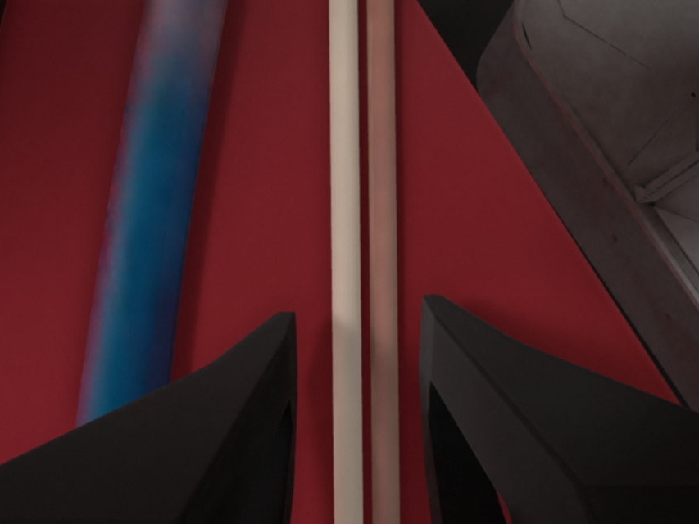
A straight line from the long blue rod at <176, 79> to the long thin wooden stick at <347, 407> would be 2 in long.
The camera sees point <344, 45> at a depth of 6 in.
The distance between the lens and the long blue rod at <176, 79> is 5 in.
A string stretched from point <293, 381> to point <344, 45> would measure 2 in.
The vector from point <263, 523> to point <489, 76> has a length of 28 in.
